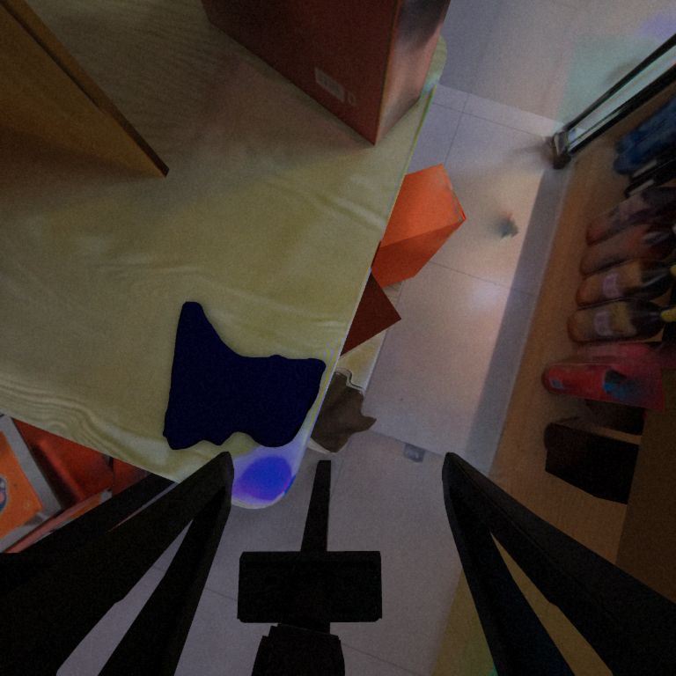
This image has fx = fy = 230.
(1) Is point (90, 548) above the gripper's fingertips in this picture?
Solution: No.
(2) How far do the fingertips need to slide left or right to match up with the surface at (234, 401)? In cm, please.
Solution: My estimate is 12.0 cm left.
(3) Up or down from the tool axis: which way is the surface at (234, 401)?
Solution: Move down.
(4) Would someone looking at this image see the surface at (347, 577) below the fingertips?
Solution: Yes.
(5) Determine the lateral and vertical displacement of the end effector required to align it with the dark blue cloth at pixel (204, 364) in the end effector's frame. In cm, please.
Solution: Go 15.7 cm left and 4.2 cm down.
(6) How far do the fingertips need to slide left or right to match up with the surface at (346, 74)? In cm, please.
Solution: My estimate is 1.0 cm right.
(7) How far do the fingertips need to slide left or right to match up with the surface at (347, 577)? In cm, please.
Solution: My estimate is 1.4 cm right.
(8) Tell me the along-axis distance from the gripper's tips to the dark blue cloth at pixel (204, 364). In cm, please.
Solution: 17.0 cm more.
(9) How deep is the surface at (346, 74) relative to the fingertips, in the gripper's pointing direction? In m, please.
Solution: 0.279 m from the fingertips.
